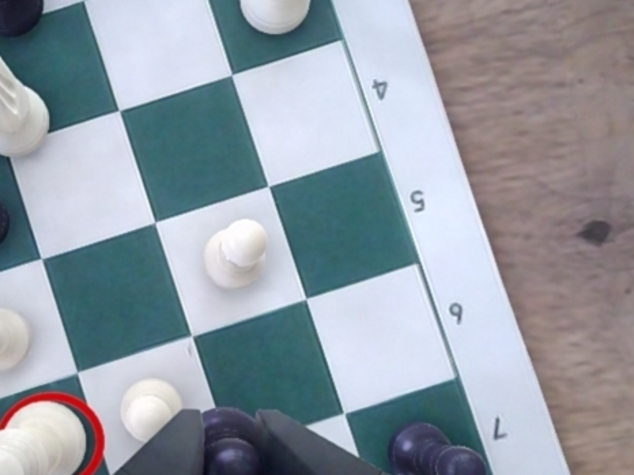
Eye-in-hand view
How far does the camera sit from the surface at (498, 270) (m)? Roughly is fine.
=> 0.20 meters.
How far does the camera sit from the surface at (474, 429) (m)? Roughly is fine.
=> 0.18 meters.
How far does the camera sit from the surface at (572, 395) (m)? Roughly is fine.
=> 0.20 meters.
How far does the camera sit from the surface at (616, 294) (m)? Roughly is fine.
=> 0.21 meters.
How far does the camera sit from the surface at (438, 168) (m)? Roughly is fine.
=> 0.20 meters.
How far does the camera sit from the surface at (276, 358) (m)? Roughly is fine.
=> 0.17 meters.
